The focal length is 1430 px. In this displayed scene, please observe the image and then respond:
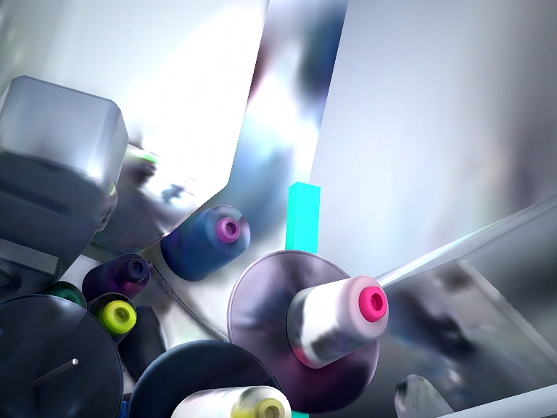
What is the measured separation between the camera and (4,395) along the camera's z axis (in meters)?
1.111

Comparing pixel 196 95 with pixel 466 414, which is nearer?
pixel 466 414

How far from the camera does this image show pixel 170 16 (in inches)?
50.76

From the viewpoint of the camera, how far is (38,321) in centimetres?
113.5

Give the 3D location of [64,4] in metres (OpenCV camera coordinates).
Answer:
(-0.188, -0.179, 1.253)

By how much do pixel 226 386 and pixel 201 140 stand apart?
0.223 metres

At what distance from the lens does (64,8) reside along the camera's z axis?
4.105 ft

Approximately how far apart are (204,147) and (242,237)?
8.97 inches

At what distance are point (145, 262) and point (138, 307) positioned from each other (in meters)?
0.096

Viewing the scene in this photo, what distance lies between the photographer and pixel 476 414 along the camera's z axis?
0.966 metres

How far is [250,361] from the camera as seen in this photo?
3.978 ft

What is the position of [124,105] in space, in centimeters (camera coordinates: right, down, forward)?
(-13.4, -9.0, 124.4)

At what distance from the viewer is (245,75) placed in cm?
130.7

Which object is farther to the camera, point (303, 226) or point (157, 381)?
point (303, 226)

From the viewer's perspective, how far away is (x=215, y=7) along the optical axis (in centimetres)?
131.3

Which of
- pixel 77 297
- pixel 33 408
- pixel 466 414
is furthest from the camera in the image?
pixel 77 297

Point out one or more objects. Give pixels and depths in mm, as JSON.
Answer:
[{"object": "blue thread cone", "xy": [206, 240], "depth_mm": 1474}, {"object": "cord", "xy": [193, 314], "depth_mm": 1547}]

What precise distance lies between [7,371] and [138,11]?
0.353m
